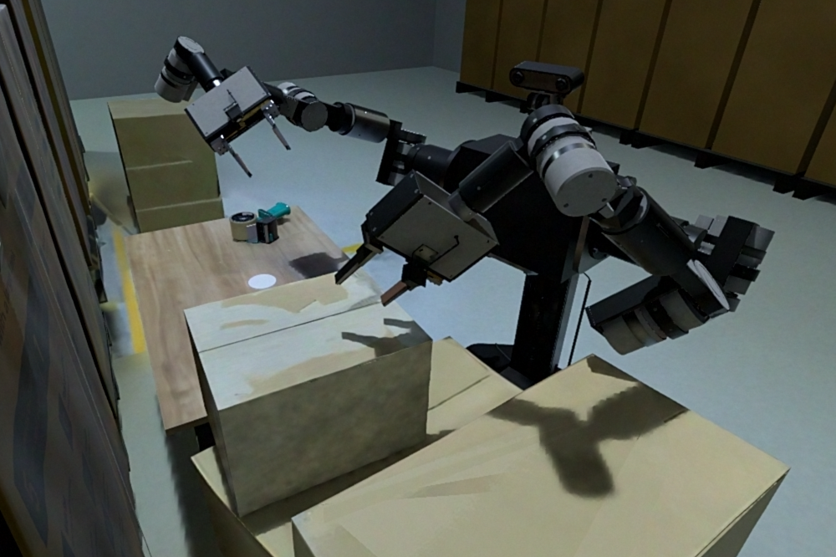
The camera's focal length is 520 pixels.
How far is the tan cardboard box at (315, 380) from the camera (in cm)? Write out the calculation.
Actual size ~ 30.1 cm
Edges: (207, 415), (432, 344)
Apparent size = sqrt((432 - 207)**2 + (415 - 344)**2) = 236 px
Depth = focal length * actual size / apparent size = 520 * 30.1 / 236 = 66.3 cm
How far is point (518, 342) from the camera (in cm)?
170.9
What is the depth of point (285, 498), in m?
0.710
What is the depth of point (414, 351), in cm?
69.2
